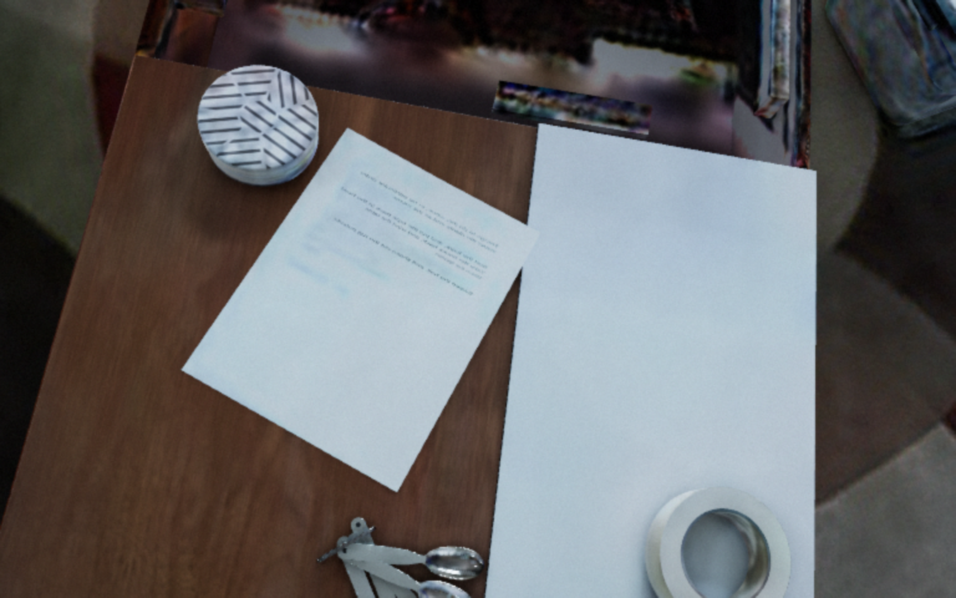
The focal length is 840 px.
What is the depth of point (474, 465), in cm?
74.4
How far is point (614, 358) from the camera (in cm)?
78.6
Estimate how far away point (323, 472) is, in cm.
72.4
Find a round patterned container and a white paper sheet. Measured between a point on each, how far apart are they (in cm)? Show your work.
Round patterned container: pixel (260, 181), depth ~ 77.8 cm
White paper sheet: pixel (360, 298), depth ~ 77.1 cm
Gap in the image plane ~ 14.3 cm
Depth gap = 77.8 - 77.1 = 0.7 cm
Distance = sqrt(gap in the image plane**2 + depth gap**2) = sqrt(14.3**2 + 0.7**2) = 14.3 cm
